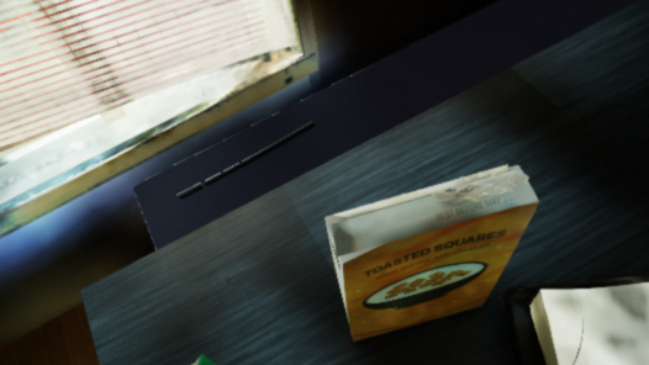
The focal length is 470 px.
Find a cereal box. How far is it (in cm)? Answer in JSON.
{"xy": [390, 275], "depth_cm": 50.4}
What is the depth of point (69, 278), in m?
1.547
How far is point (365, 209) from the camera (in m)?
0.449
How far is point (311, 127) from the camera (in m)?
1.273
